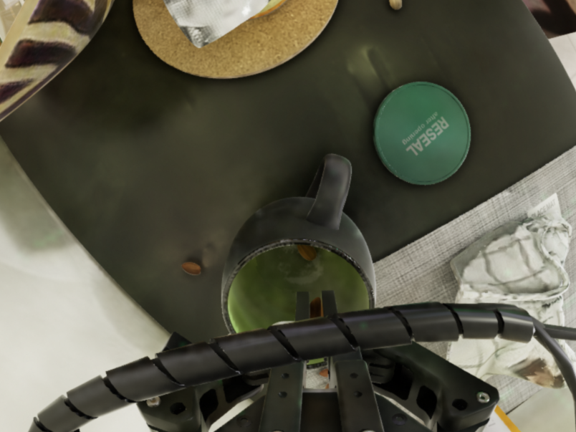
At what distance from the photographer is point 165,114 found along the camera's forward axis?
10.23 inches

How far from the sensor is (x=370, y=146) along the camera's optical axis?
0.259 meters

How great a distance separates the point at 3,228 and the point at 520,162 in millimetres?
488

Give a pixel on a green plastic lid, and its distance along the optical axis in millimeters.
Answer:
(404,142), 249 millimeters

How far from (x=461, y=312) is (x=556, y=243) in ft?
0.798

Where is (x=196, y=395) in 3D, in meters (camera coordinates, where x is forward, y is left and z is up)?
(0.100, 0.033, -0.063)

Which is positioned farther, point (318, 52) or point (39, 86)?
point (318, 52)

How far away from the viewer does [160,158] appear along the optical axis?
270mm

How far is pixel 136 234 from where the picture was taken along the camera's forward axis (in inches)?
11.41

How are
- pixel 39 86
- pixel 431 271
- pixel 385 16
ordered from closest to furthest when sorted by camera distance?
pixel 39 86 → pixel 385 16 → pixel 431 271

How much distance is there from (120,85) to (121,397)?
0.891 ft

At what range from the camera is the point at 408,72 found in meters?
0.241

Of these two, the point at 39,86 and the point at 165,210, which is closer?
the point at 39,86

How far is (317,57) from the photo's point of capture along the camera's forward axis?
24.2 centimetres

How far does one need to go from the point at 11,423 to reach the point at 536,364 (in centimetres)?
42.6

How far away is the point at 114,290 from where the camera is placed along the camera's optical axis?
305 mm

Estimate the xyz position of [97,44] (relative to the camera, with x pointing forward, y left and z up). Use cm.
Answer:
(24.3, 18.1, 16.2)

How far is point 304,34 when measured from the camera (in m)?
0.230
